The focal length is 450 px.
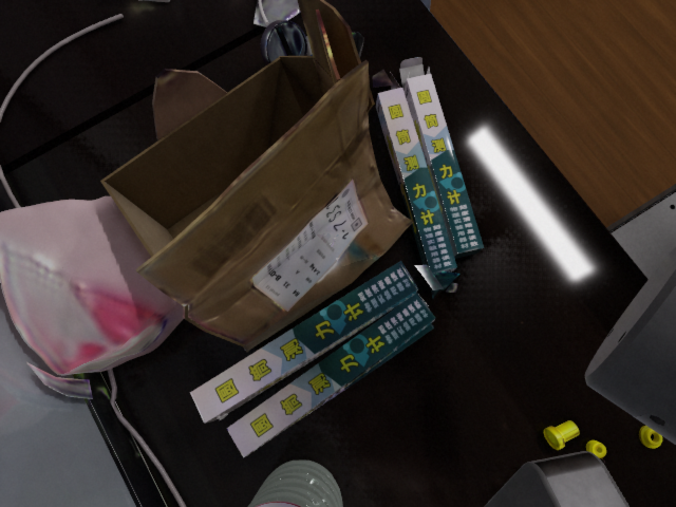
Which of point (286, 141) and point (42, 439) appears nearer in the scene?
point (286, 141)

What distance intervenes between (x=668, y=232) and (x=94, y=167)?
96.5 centimetres

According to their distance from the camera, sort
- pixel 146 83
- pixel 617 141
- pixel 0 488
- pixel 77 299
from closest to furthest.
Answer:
pixel 0 488 → pixel 77 299 → pixel 146 83 → pixel 617 141

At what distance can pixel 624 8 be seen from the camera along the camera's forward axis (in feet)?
4.733

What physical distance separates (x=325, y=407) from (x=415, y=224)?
0.220 metres

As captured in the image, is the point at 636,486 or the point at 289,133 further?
the point at 636,486

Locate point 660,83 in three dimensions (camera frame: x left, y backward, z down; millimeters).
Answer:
(-983, -1381, -516)

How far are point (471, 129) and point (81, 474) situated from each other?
53.7 cm

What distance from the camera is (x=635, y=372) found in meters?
0.129

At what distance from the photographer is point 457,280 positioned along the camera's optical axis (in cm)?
51.2

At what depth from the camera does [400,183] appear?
0.525 m

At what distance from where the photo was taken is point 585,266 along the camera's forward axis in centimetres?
51.4

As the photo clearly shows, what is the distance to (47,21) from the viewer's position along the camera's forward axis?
1.954ft

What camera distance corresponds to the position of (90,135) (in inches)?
22.00

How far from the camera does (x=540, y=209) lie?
1.738ft

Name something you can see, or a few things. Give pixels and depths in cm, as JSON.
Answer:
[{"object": "white cord", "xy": [125, 424], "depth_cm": 47.7}, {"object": "cardboard box", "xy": [279, 232], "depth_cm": 36.6}, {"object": "packed box", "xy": [268, 424], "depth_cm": 42.1}]

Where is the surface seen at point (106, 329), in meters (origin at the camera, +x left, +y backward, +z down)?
(0.213, -0.416, 0.069)

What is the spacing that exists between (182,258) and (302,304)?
0.162 meters
